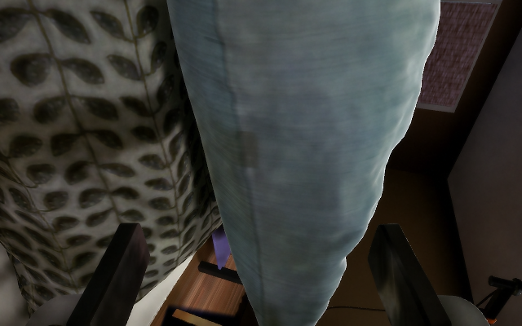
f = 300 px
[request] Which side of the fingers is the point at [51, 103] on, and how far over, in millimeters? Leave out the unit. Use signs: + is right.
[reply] -108
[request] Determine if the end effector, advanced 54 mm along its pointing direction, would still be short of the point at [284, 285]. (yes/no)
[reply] No.
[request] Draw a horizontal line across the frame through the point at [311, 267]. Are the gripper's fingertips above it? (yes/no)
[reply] Yes.
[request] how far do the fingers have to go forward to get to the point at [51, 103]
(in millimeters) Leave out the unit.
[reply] 54
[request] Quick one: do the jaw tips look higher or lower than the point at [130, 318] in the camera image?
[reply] Higher.
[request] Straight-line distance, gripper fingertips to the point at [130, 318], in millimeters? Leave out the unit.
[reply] 407
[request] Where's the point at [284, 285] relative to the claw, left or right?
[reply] right
